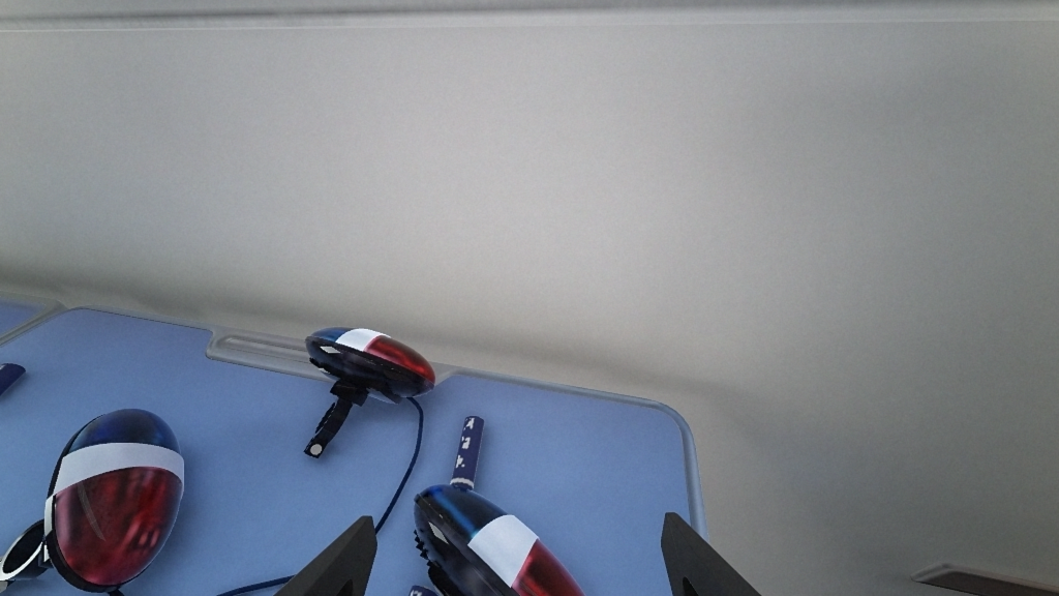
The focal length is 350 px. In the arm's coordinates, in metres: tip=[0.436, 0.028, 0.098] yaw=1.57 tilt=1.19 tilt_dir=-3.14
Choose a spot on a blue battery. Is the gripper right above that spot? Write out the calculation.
Blue battery: pixel (469, 454)
Going straight down, the gripper lands at: (522, 571)
Offset right in the image ≈ -0.036 m
Offset up in the image ≈ 0.066 m
Image right, in the arm's axes = (cos(yaw), sin(yaw)) = (cos(1.57), sin(1.57)) = (0.001, 1.000)
Image up, in the arm's axes = (-sin(yaw), cos(yaw)) = (-1.000, 0.001)
Move = offset right × image right + offset up × image up = -0.036 × (0.001, 1.000) + 0.066 × (-1.000, 0.001) = (-0.066, -0.036) m
Target = tip + move = (0.436, 0.028) + (-0.066, -0.036) = (0.370, -0.008) m
Distance to move = √((-0.066)² + (-0.036)²) = 0.075 m
Lined up (within 0.02 m)? 0.075 ≥ 0.02, so no
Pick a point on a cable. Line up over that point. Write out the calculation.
Cable: pixel (397, 494)
Going straight down, the gripper lands at: (522, 571)
Offset right in the image ≈ -0.078 m
Offset up in the image ≈ 0.048 m
Image right, in the arm's axes = (cos(yaw), sin(yaw)) = (cos(1.57), sin(1.57)) = (0.001, 1.000)
Image up, in the arm's axes = (-sin(yaw), cos(yaw)) = (-1.000, 0.001)
Move = offset right × image right + offset up × image up = -0.078 × (0.001, 1.000) + 0.048 × (-1.000, 0.001) = (-0.048, -0.078) m
Target = tip + move = (0.436, 0.028) + (-0.048, -0.078) = (0.388, -0.050) m
Distance to move = √((-0.048)² + (-0.078)²) = 0.092 m
Lined up before moving (within 0.02 m)? 0.092 ≥ 0.02, so no
